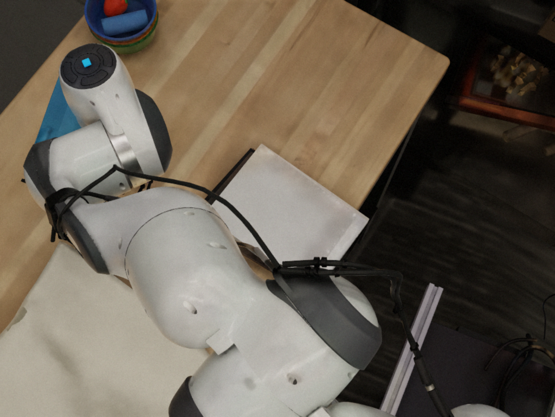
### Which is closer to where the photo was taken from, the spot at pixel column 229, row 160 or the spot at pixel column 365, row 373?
spot at pixel column 229, row 160

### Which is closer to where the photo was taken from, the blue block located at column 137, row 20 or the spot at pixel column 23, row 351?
spot at pixel column 23, row 351

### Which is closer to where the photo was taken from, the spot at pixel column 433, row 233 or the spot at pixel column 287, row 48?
spot at pixel column 287, row 48

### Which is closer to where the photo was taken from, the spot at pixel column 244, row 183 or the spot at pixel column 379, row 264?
spot at pixel column 244, row 183

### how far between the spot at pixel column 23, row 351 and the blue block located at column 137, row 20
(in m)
0.58

